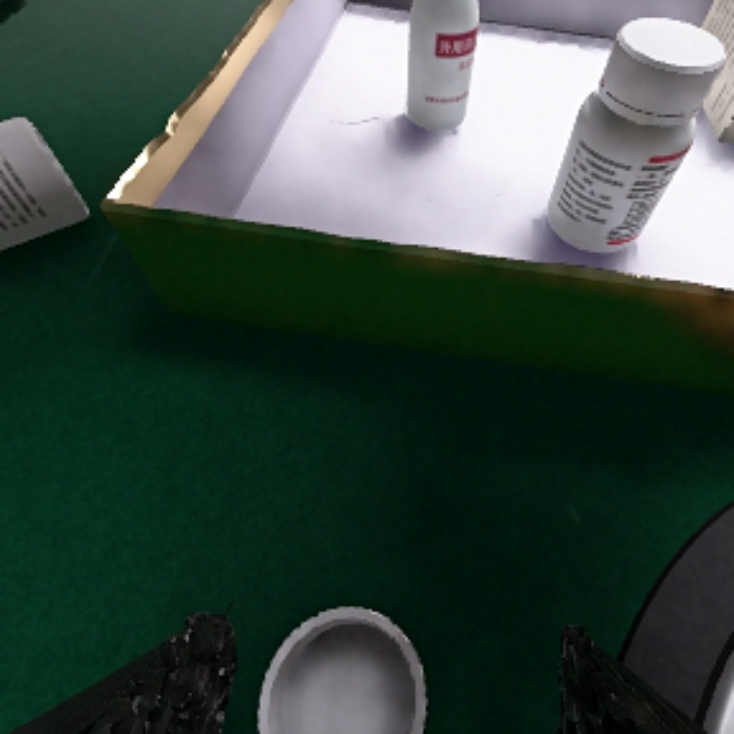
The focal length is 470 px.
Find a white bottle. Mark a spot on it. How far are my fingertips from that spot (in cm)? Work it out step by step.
Where the fingertips would meet: at (395, 652), depth ≈ 8.6 cm
White bottle: at (439, 24), depth ≈ 17.3 cm
Ahead = object depth − fingertip depth = 17.3 − 8.6 = 8.7 cm
Right of the fingertips ≈ 1.1 cm
Down from the fingertips ≈ -17.7 cm
Straight-line distance = √(ahead² + right² + down²) = √(8.7² + 1.1² + (-17.7)²) = 19.8 cm
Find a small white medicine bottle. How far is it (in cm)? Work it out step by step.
Pixel: (610, 161)
Opposite edges: (593, 251), (637, 122)
Size in the image = √((637 − 593)² + (251 − 122)²) = 136 px
True size ≈ 4.3 cm
Depth = focal length × true size / size in the image = 470 × 4.3 / 136 = 14.9 cm
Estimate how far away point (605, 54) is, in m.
0.254
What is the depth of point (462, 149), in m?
0.202
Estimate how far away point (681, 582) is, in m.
0.116
